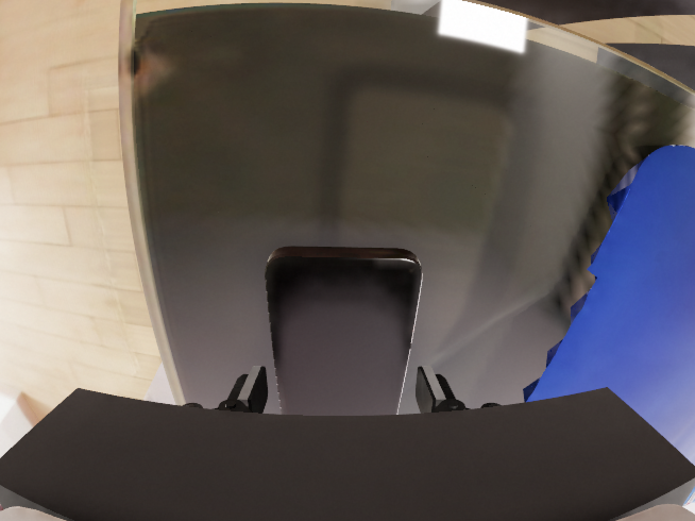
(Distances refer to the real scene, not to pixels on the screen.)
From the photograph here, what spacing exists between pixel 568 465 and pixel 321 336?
16.5 centimetres

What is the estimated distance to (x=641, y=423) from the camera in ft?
0.124

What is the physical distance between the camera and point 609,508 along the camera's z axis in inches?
1.01

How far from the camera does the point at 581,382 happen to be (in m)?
0.221

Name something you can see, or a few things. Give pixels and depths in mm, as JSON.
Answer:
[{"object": "black rectangular slab", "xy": [333, 356], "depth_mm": 201}]

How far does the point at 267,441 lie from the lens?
4.2cm

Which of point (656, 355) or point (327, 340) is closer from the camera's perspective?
point (327, 340)

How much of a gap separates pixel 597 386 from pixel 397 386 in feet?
0.554

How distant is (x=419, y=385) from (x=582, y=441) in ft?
0.527

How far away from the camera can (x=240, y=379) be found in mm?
184

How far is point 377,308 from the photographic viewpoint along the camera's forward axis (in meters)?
0.185

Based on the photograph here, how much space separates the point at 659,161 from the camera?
0.143 meters

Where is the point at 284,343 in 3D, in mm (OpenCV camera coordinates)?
(-35, 46, 196)

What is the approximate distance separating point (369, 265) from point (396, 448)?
0.134 meters

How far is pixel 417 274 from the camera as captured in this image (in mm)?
176

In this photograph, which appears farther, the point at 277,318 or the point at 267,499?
the point at 277,318

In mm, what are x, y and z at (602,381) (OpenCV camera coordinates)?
(199, 95, 227)

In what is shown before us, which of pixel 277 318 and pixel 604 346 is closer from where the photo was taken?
pixel 277 318
